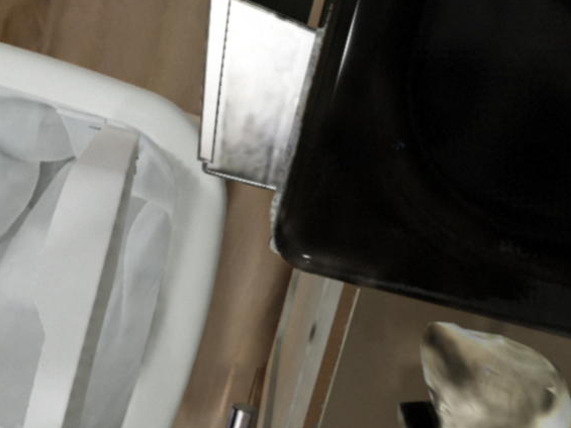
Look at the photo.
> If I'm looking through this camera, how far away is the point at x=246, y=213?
~113.4 cm
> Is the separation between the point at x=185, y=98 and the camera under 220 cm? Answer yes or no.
Yes
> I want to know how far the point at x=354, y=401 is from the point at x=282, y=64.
~11.9 cm
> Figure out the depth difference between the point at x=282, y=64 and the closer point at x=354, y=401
~5.2 cm
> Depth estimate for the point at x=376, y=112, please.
~20.2 cm
